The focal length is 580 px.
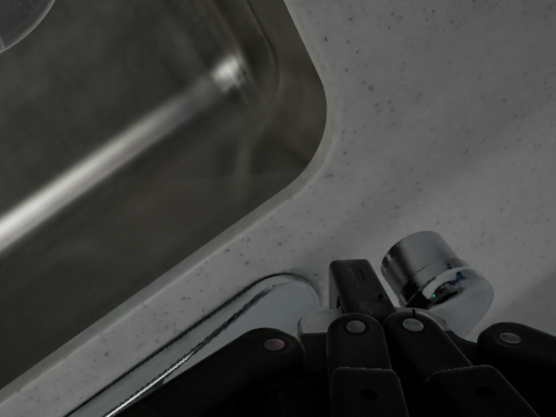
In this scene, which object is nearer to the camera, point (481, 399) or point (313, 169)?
point (481, 399)

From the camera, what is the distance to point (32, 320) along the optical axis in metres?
0.353

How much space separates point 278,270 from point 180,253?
0.057 meters

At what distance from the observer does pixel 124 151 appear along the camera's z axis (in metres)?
0.411

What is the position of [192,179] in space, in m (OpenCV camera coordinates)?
(-0.057, -0.019, 0.382)

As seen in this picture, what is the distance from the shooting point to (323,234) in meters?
0.335

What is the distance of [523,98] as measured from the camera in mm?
346

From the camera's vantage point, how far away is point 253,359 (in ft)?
0.375

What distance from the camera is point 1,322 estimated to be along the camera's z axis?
366mm

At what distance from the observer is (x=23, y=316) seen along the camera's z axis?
36.0 cm

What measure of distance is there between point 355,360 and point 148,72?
32.5 cm

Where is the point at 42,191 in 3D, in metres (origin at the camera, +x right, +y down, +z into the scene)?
(-0.167, -0.012, 0.404)

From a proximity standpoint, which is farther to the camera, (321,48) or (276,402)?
(321,48)

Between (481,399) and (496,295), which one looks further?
(496,295)

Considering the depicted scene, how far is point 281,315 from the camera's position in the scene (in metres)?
0.338

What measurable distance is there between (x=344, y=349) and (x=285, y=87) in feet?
0.915

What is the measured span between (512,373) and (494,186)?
0.278 m

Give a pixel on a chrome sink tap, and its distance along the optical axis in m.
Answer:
[432,282], 0.161 m
